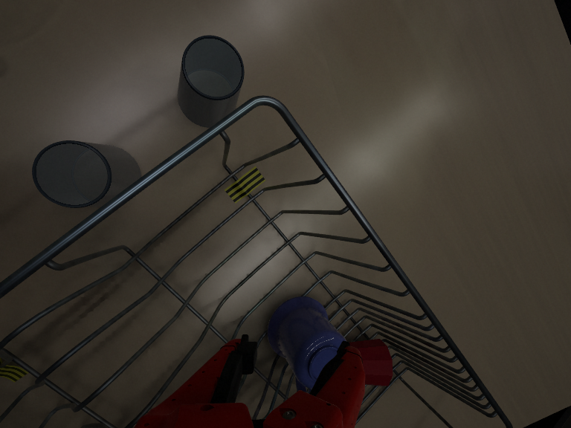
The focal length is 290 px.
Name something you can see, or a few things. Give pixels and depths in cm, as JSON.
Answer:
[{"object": "clear grey cup", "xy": [62, 185], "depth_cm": 15.2}, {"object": "metal dish rack", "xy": [30, 267], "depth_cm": 11.9}]

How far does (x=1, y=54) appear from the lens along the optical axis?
19.1cm

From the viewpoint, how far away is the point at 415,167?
302 mm

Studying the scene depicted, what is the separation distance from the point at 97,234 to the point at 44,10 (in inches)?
6.11

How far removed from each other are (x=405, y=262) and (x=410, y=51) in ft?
0.70

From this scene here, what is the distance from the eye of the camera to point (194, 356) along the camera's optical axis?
0.830 ft

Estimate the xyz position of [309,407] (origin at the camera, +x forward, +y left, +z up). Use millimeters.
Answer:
(100, -8, -67)

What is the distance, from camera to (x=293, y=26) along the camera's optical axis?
247 millimetres

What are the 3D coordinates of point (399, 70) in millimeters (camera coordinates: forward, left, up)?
(283, -111, 140)

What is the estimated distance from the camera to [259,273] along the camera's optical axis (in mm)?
262

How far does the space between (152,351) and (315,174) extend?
20.6 centimetres

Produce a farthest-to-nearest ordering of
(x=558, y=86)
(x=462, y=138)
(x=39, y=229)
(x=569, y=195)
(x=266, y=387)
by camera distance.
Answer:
(x=569, y=195), (x=558, y=86), (x=462, y=138), (x=266, y=387), (x=39, y=229)

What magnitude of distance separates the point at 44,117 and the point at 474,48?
0.40m

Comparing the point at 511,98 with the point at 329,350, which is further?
the point at 511,98

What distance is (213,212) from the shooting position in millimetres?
244

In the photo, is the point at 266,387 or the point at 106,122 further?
the point at 266,387

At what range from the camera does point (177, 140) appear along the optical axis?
229mm

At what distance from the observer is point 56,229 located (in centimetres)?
21.1
